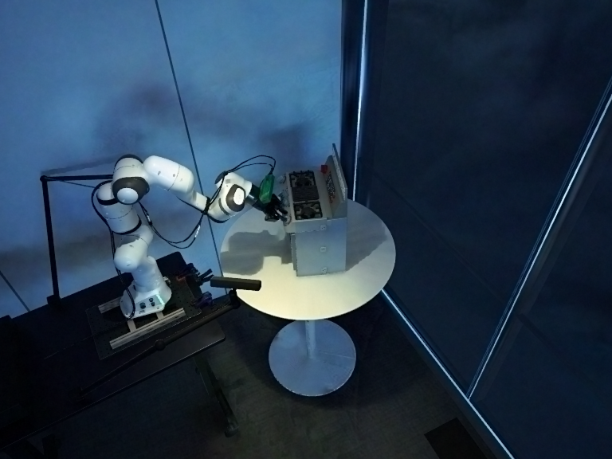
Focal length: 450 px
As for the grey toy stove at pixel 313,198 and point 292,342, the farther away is point 292,342.
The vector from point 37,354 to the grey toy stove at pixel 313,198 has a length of 138cm.
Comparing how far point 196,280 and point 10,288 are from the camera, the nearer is point 196,280.
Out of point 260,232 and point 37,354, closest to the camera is point 37,354.
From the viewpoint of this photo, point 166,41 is 215cm away.
